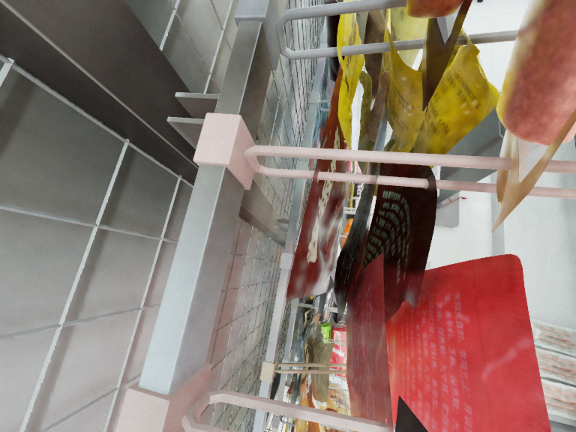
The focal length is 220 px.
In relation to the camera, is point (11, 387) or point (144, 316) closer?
point (11, 387)

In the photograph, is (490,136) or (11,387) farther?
(490,136)

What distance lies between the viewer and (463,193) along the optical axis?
1.508 m

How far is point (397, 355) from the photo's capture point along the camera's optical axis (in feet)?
0.739

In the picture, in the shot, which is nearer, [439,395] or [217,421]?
[439,395]

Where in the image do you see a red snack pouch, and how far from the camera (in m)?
[369, 324], 0.144 m

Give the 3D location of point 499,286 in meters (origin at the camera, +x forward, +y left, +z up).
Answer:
(0.108, -0.103, -0.034)

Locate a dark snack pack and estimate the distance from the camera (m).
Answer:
(341, 262), 0.230 m

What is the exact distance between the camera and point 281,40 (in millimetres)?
151

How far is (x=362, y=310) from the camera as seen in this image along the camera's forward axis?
171mm

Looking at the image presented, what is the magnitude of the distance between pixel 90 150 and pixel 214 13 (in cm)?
17.2

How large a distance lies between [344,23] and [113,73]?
5.64 inches

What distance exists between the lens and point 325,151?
0.359 ft

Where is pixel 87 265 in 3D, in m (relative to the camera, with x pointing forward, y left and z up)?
(0.120, 0.108, -0.027)

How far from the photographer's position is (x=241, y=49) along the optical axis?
0.127 m

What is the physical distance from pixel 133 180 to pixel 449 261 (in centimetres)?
173.1

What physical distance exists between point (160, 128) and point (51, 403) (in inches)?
5.87

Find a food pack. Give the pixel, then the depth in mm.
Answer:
[439,14], 93 mm

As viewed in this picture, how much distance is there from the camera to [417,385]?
18.2 centimetres

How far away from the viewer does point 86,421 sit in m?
0.132
